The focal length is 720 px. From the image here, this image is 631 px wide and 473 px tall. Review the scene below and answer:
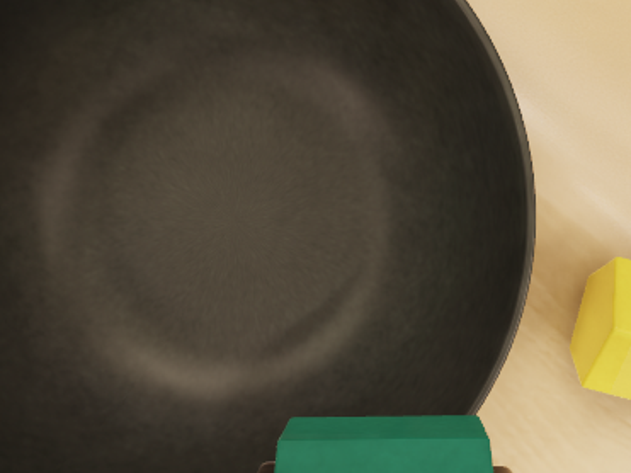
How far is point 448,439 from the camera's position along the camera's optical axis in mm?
120

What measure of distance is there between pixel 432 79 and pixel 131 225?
10.8 cm

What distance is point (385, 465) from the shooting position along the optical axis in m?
0.118

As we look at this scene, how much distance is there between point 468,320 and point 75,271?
12.7 cm

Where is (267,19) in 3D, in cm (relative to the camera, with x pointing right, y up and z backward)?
(-1.4, 6.5, -22.2)

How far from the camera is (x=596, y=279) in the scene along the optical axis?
214mm

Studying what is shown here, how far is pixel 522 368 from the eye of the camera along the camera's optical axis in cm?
22.8

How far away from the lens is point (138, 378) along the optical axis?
232 mm

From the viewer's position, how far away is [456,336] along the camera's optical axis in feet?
0.634

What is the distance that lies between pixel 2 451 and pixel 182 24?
0.432 feet

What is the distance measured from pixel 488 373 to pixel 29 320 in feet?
0.463

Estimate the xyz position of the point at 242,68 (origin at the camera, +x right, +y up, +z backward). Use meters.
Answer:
(-0.022, 0.053, -0.232)

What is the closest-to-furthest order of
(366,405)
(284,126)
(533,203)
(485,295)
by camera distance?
(533,203)
(485,295)
(366,405)
(284,126)

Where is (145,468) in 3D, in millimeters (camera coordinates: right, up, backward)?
(-49, -67, -208)

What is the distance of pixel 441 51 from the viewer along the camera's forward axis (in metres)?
0.188

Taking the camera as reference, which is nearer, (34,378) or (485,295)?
(485,295)

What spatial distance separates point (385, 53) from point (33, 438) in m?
0.146

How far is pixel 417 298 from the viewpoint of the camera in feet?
0.710

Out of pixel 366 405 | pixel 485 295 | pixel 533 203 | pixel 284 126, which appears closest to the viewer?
pixel 533 203

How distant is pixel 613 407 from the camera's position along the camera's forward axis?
225 millimetres

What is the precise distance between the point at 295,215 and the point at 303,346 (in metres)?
0.042

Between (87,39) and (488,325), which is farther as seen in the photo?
(87,39)

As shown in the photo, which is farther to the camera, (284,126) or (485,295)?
(284,126)
